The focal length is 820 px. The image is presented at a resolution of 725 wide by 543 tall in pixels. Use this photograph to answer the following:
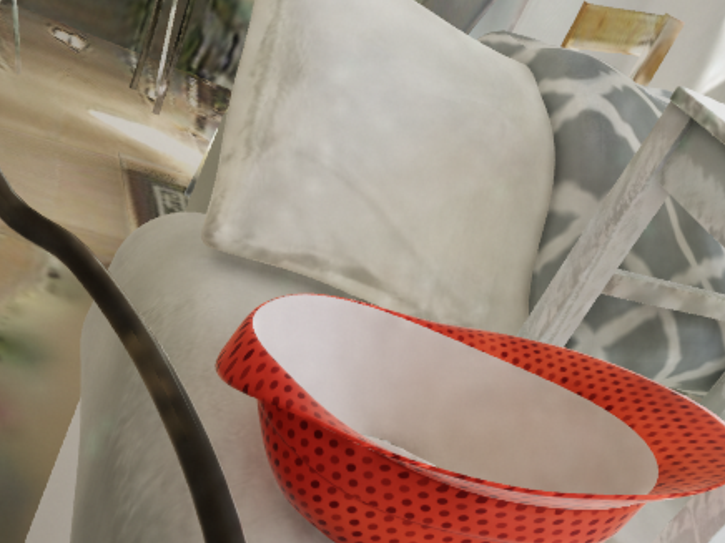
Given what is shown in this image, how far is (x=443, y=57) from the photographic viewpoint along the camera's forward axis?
29.28 inches

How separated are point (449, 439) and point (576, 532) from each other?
0.139 meters

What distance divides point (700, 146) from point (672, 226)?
224mm

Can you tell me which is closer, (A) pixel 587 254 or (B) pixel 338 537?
(B) pixel 338 537

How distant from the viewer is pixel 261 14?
0.731 m

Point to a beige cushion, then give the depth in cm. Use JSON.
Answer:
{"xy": [416, 145], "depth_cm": 70.4}

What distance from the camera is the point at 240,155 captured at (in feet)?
2.196

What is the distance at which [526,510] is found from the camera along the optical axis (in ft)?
1.140

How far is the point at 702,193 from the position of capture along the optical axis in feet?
1.848

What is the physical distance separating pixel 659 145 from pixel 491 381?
0.805 ft

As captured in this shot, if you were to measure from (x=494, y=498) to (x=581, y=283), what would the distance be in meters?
0.344

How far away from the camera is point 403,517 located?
14.23 inches

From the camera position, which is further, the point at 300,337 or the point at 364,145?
the point at 364,145

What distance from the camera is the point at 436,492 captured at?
35.0 cm

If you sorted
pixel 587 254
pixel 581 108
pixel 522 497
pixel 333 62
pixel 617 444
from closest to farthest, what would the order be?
pixel 522 497 → pixel 617 444 → pixel 587 254 → pixel 333 62 → pixel 581 108

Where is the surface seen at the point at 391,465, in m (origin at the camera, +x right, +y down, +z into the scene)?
(0.013, 0.084, 0.354)

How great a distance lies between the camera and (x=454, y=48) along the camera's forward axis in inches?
30.06

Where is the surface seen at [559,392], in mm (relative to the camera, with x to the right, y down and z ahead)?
(115, 71, 475)

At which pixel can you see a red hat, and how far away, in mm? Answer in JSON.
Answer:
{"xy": [496, 513], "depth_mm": 351}
